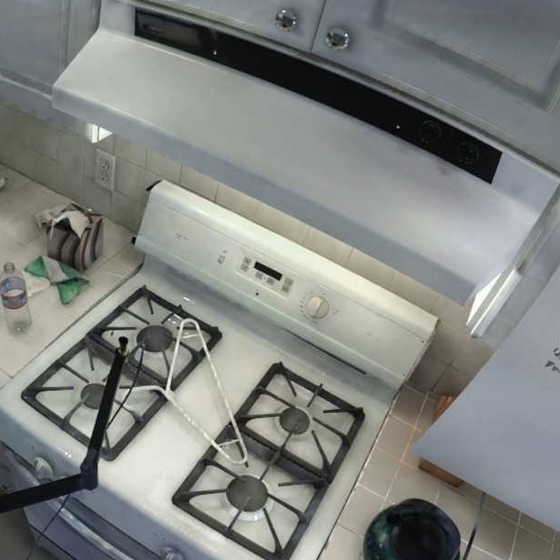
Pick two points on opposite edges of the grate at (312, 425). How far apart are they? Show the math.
True size: about 25.9 cm
Edge pixels: (251, 391), (350, 447)
Apparent size = sqrt((350 - 251)^2 + (447 - 391)^2) = 114 px
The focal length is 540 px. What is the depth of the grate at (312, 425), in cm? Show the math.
Depth = focal length * true size / apparent size = 540 * 25.9 / 114 = 122.7 cm
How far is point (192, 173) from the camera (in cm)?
127.2
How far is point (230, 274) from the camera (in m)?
1.239
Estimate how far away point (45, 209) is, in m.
1.480
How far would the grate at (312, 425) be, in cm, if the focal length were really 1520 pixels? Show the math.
Depth = focal length * true size / apparent size = 1520 * 25.9 / 114 = 345.3 cm
